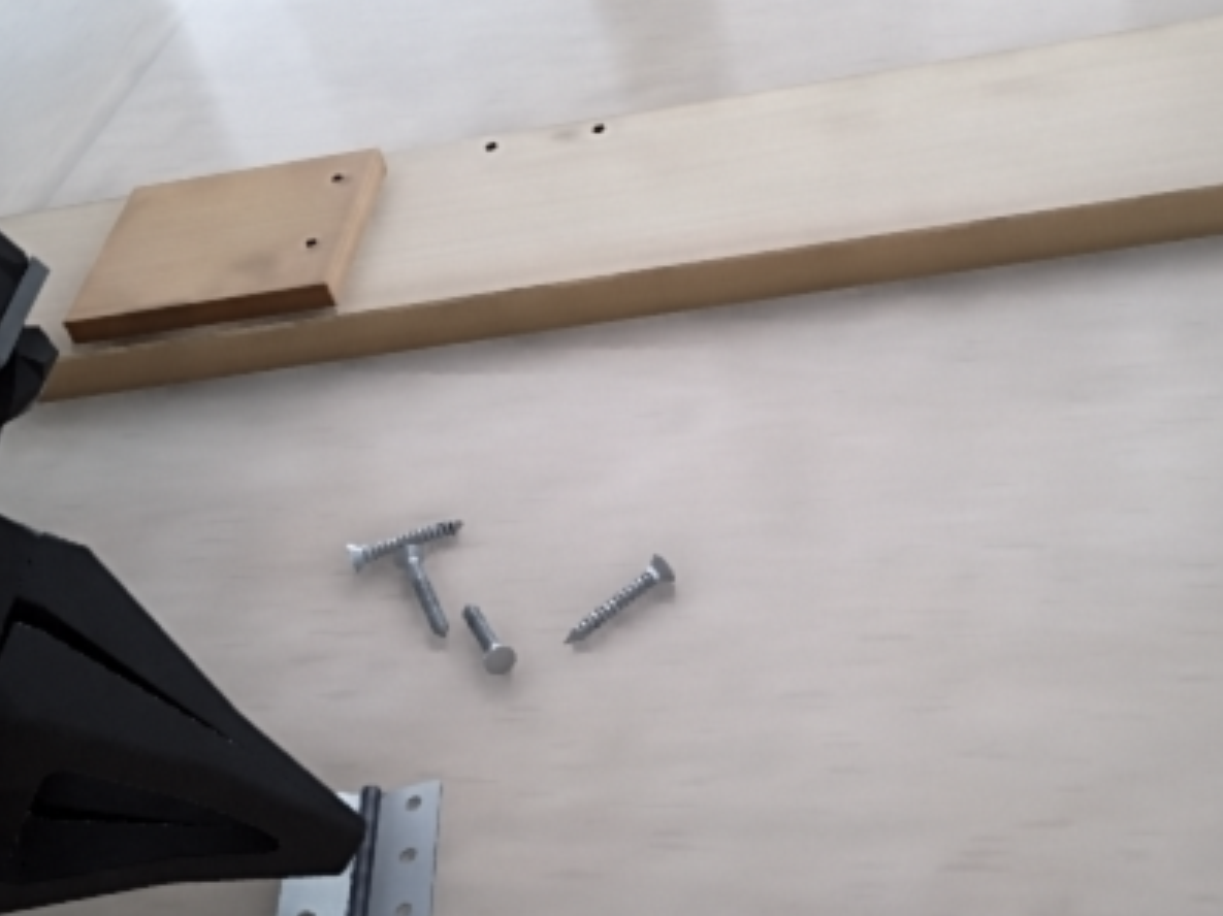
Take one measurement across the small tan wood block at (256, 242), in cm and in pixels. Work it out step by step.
Physical size ≈ 8.1 cm
Edges: (90, 270), (367, 224)
Apparent size = √((367 − 90)² + (270 − 224)²) = 281 px
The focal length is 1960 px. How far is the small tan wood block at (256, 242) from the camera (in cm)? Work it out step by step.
Distance = focal length × physical size / apparent size = 1960 × 8.1 / 281 = 56.5 cm
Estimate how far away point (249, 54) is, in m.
0.687
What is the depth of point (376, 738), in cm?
42.5
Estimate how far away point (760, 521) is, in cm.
44.7
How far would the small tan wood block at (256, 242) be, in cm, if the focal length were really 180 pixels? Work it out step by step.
Distance = focal length × physical size / apparent size = 180 × 8.1 / 281 = 5.2 cm
